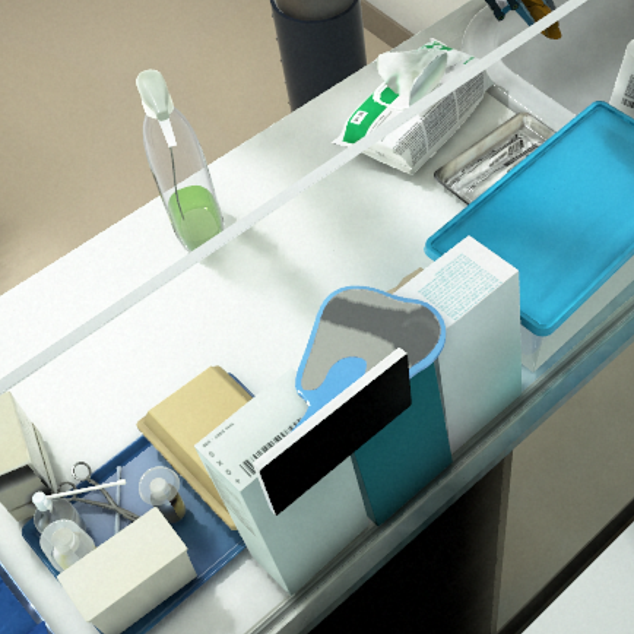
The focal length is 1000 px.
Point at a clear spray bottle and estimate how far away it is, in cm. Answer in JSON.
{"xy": [177, 177], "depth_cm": 121.3}
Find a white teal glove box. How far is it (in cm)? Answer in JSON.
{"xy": [463, 294], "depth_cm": 101.4}
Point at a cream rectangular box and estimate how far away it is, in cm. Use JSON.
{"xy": [119, 593], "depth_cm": 99.3}
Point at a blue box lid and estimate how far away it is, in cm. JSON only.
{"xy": [576, 202], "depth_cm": 121.7}
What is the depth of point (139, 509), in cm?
113.0
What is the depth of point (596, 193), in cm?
122.5
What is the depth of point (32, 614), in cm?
105.5
